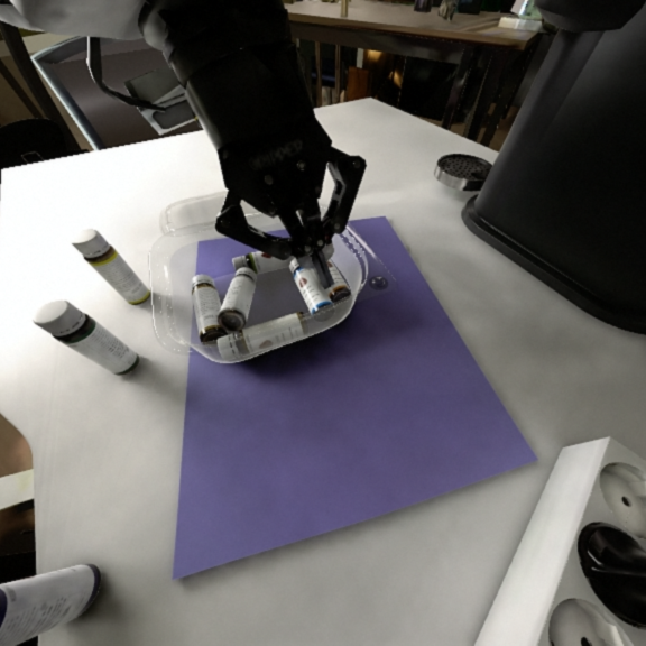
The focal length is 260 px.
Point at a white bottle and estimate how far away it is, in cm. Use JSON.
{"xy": [12, 607], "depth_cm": 11.0}
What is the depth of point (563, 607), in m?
0.134
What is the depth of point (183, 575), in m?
0.152
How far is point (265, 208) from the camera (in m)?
0.194
